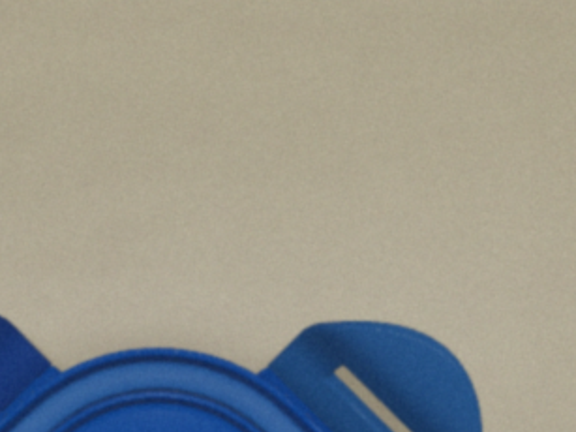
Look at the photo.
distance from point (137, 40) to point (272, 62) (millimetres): 25
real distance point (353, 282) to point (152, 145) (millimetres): 43
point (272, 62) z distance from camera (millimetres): 154
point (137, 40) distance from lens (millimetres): 152
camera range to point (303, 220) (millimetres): 146
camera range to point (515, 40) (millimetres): 162
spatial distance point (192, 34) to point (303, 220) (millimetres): 41
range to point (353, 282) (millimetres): 144
